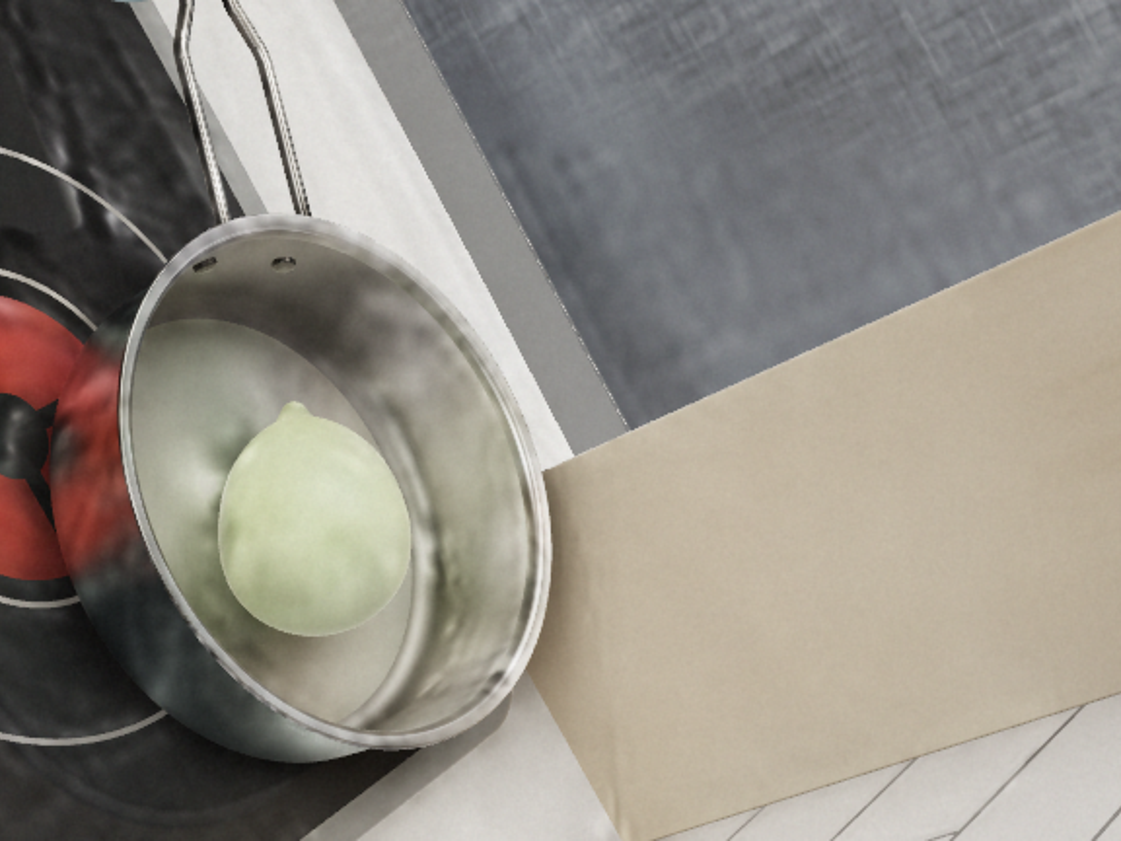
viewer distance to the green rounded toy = 507mm
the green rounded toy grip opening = 36mm
